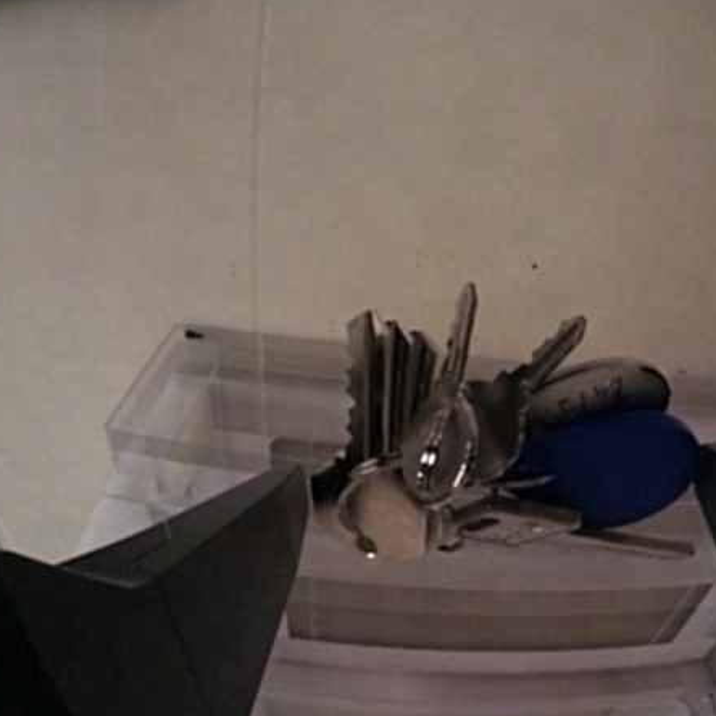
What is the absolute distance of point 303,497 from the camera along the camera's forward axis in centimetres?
10.9

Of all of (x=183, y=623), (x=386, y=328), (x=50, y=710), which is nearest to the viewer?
(x=50, y=710)

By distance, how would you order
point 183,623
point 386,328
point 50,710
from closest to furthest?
point 50,710
point 183,623
point 386,328

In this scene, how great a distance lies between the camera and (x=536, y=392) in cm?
9.4

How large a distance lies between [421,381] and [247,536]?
37 mm

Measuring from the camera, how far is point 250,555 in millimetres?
84

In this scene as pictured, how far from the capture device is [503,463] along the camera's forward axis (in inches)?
3.41

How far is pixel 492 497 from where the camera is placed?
0.094 meters

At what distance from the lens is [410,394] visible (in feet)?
0.310

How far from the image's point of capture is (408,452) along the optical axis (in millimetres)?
89

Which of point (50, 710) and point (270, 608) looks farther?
point (270, 608)

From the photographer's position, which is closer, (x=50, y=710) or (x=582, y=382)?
(x=50, y=710)

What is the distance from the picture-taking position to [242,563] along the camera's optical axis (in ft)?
0.266

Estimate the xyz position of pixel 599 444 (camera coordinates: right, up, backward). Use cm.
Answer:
(4.1, -1.5, -9.2)

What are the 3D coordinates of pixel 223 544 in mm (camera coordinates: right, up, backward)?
(-19, -25, -76)

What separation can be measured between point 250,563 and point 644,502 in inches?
2.95

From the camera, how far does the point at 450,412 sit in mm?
81

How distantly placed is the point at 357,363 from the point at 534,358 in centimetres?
2.8

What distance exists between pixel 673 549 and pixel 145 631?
0.106m

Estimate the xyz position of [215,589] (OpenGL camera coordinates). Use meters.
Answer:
(-0.020, -0.031, -0.073)

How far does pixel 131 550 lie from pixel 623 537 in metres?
0.092

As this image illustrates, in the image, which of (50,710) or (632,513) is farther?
(632,513)
